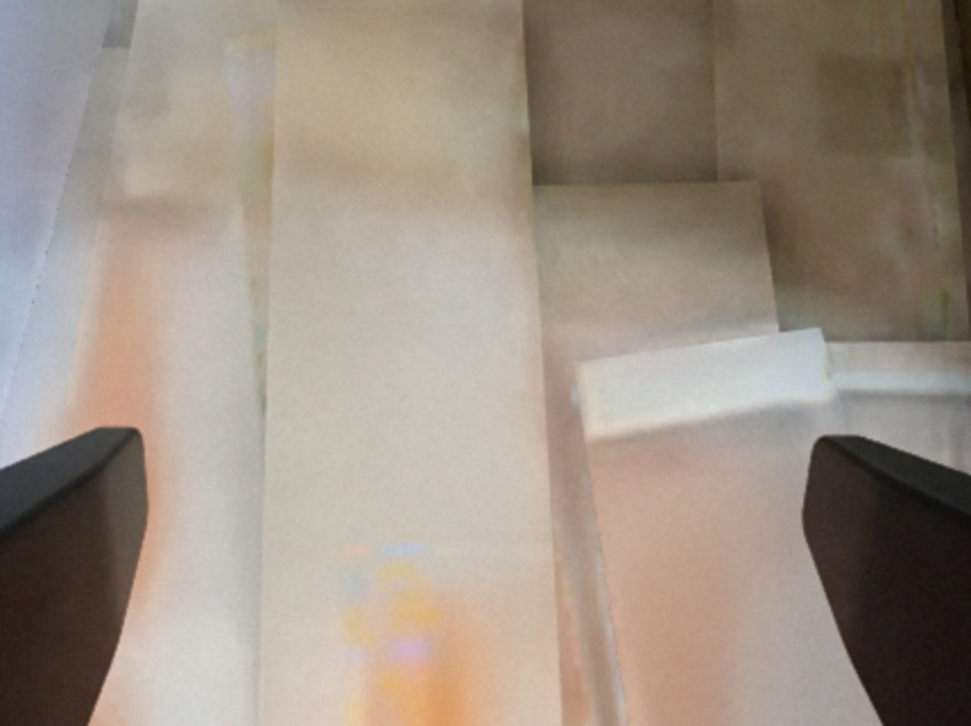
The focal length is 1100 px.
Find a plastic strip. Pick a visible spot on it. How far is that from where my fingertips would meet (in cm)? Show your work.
Where the fingertips would meet: at (474, 484), depth ≈ 10.9 cm
Plastic strip: at (440, 385), depth ≈ 18.2 cm
Forward = object depth − fingertip depth = 18.2 − 10.9 = 7.3 cm
Right of the fingertips ≈ 0.0 cm
Down from the fingertips ≈ -0.7 cm
Distance = √(forward² + right² + down²) = √(7.3² + 0.0² + (-0.7)²) = 7.3 cm
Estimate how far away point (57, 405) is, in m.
0.186
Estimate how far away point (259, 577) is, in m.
0.178
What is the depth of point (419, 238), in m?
0.189
